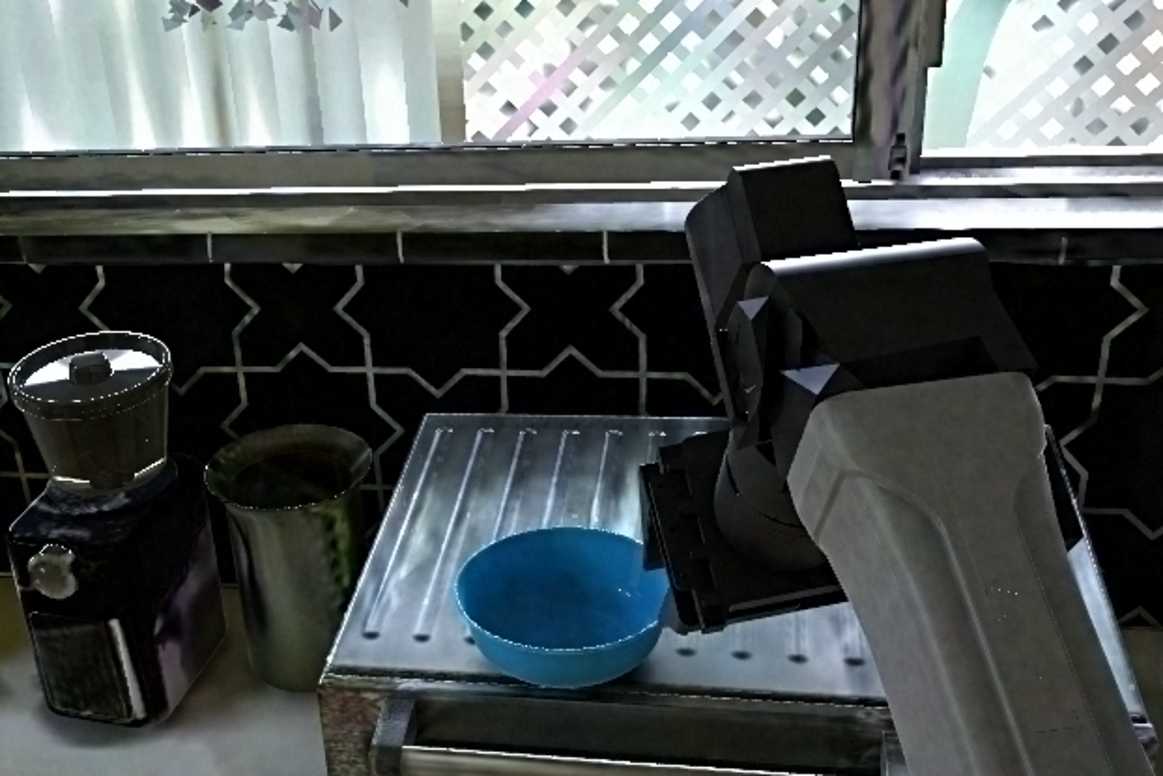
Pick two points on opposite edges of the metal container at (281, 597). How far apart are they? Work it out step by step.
Real span ≈ 21.0 cm
Edges: (276, 687), (291, 424)
Span in the image = √((291 − 276)² + (687 − 424)²) = 263 px
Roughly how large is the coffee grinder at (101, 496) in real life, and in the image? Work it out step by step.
Real span ≈ 30.8 cm
Edges: (75, 336), (140, 727)
Span in the image = √((140 − 75)² + (727 − 336)²) = 396 px
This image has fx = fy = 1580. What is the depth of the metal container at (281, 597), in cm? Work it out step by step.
Distance = focal length × real span ÷ span in the image = 1580 × 21.0 ÷ 263 = 126.2 cm
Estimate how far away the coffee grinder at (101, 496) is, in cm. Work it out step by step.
Distance = focal length × real span ÷ span in the image = 1580 × 30.8 ÷ 396 = 122.9 cm
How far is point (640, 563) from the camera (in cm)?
86.1
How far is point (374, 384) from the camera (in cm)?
126.2
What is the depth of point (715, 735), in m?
0.80
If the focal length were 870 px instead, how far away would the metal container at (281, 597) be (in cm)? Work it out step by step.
Distance = focal length × real span ÷ span in the image = 870 × 21.0 ÷ 263 = 69.5 cm
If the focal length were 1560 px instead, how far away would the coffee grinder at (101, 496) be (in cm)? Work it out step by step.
Distance = focal length × real span ÷ span in the image = 1560 × 30.8 ÷ 396 = 121.3 cm
